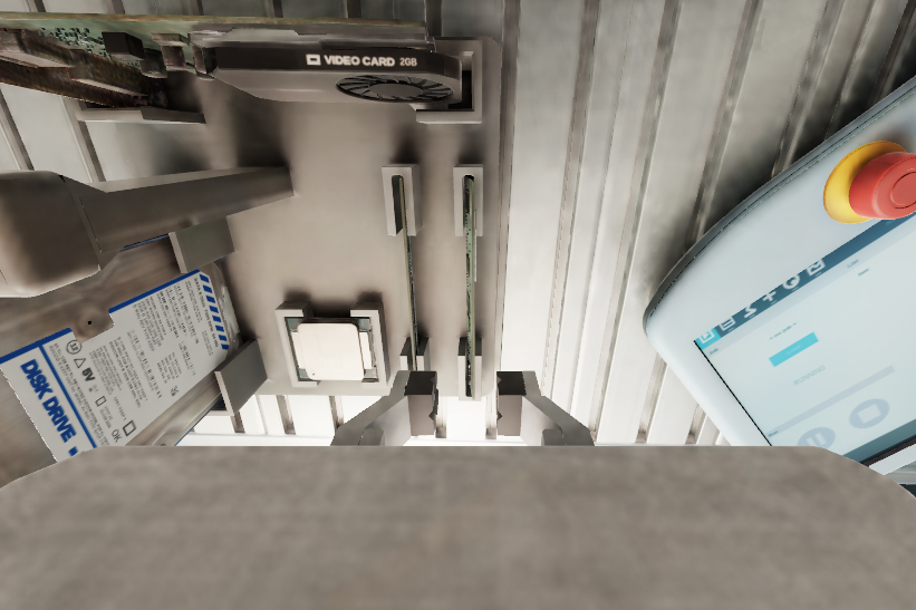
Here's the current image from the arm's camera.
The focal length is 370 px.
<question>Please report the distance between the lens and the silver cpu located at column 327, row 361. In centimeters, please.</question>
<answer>24.4 cm</answer>
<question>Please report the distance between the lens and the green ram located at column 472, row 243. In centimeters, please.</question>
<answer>19.6 cm</answer>
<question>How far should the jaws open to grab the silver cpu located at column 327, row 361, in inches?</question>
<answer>2.0 in</answer>
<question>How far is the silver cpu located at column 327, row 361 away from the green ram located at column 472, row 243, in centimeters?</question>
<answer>12.8 cm</answer>
